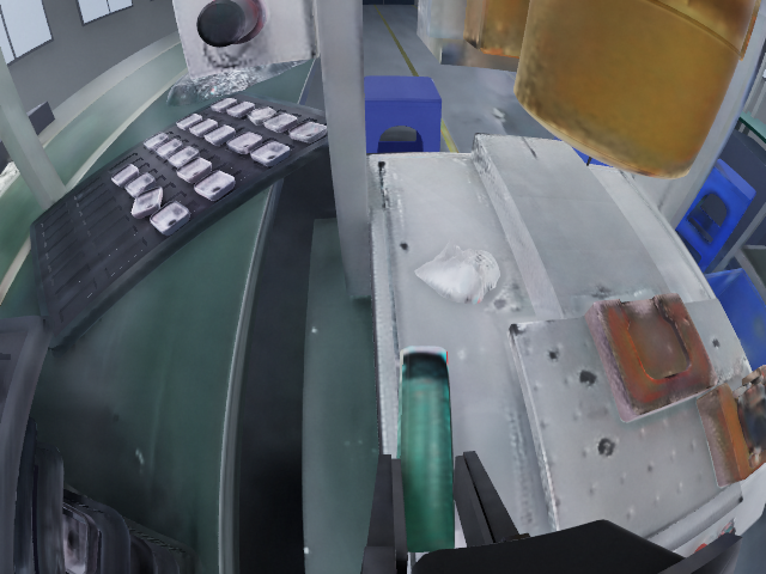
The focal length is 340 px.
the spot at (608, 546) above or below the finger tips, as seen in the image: below
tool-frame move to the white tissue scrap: 0.042m to the right, 0.055m up, 0.136m forward
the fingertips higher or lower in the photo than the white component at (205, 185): lower
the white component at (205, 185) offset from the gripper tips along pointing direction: 0.249m
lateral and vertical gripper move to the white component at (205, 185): 0.210m to the left, 0.140m up
